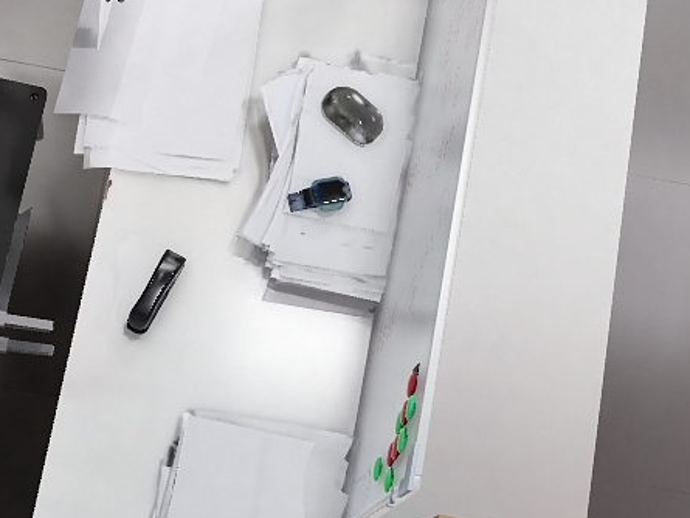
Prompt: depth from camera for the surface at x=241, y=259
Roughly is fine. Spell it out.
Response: Seven feet.

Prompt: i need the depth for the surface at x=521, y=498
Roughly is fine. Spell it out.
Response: Seven feet.

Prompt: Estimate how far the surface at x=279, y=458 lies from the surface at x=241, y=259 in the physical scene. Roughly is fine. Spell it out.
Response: One foot.

